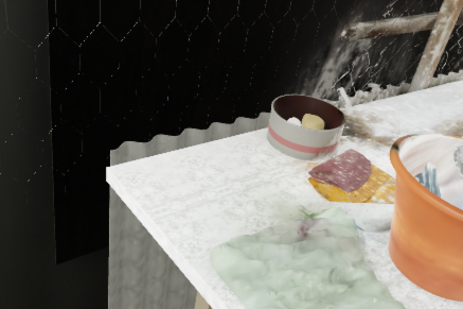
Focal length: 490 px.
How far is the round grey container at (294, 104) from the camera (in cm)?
109.4
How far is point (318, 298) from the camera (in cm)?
72.9
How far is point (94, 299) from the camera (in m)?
1.681
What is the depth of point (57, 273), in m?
1.518
